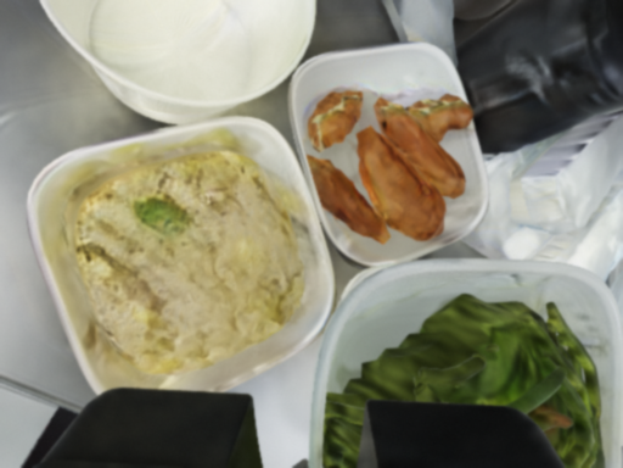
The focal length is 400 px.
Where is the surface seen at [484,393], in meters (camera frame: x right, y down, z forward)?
(0.060, 0.055, 0.139)

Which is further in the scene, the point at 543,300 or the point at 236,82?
the point at 236,82

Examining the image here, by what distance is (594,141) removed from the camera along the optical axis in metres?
0.307

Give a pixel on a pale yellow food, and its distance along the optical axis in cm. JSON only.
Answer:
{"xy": [196, 269], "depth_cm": 21.3}

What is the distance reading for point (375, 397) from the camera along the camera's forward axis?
0.145 metres

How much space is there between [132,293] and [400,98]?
0.249m

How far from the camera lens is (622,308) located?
15.85 inches

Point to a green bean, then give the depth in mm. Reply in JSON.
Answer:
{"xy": [532, 402], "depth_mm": 139}

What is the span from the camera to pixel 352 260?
259mm

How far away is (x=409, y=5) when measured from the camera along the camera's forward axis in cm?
31.5

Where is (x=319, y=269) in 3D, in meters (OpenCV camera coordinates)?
(0.005, 0.023, 0.262)

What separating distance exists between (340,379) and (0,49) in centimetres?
26.8

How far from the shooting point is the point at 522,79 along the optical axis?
10.41 inches

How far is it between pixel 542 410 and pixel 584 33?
0.667ft

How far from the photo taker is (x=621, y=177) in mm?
367

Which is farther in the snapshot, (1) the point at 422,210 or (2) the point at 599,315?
(1) the point at 422,210

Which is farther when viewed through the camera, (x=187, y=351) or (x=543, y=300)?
(x=187, y=351)

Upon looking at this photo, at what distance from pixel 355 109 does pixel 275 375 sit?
19.9 cm

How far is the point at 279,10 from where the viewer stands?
10.07 inches
